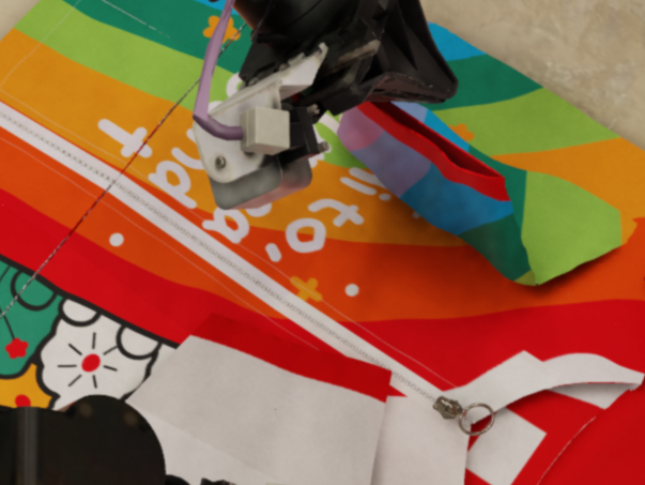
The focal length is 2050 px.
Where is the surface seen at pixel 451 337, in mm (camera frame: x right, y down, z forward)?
(69, 51, 1094)

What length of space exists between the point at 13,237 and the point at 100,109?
8.9 centimetres

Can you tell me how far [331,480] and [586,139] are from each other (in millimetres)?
249

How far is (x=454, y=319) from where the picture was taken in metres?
1.099

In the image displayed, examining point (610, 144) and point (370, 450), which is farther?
point (610, 144)

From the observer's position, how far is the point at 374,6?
975 mm

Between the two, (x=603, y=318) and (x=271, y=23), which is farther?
(x=603, y=318)

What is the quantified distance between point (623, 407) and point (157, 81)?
316 mm

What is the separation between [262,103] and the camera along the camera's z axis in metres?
0.930

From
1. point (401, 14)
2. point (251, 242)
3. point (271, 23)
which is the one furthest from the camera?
point (251, 242)

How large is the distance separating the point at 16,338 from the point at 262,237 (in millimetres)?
144

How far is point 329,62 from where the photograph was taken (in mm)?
955

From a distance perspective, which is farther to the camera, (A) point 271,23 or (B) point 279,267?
(B) point 279,267

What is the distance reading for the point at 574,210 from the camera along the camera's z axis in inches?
44.24

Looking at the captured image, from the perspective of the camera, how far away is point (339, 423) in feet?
3.506

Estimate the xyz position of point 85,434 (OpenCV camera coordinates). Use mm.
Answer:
(-96, 78, 830)

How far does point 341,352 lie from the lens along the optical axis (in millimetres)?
1094

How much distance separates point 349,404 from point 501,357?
86mm

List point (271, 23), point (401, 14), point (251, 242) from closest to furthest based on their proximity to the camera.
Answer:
1. point (271, 23)
2. point (401, 14)
3. point (251, 242)

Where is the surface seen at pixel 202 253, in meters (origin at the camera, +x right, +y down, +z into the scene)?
(-0.065, 0.006, 1.113)

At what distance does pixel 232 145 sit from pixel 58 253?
201 mm

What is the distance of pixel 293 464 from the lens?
1.055m

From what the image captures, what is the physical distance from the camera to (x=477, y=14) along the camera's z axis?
47.18 inches
